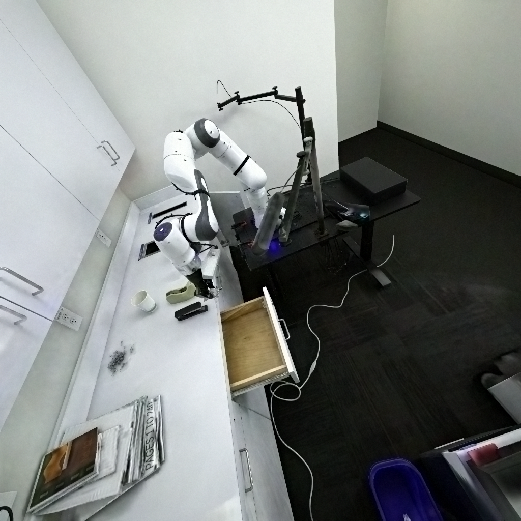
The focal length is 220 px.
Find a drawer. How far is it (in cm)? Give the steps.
Position in the image: (255, 357)
Edge pixels: (247, 301), (264, 385)
Size in pixels = √((264 − 247)² + (385 − 301)²) = 86 px
Real size ≈ 38.1 cm
Distance = focal length × real size / size in pixels = 220 × 38.1 / 86 = 97.5 cm
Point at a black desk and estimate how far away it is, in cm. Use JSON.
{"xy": [307, 216], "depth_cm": 137.1}
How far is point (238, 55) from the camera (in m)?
1.48
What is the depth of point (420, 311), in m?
1.60
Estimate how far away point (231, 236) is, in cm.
236.4
